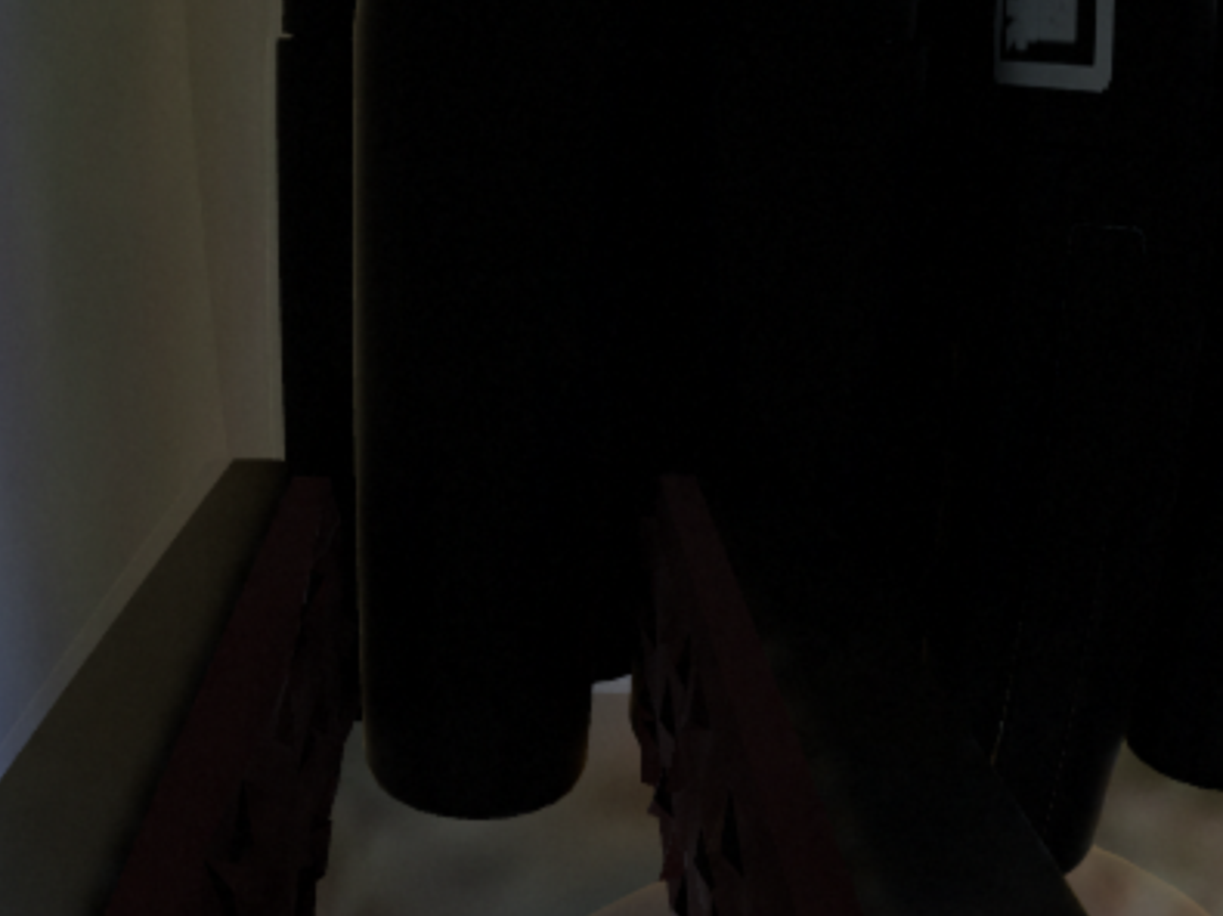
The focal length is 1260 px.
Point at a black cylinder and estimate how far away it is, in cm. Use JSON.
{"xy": [459, 218], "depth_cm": 6.1}
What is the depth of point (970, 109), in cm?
7.2
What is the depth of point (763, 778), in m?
0.039
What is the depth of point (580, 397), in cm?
6.5
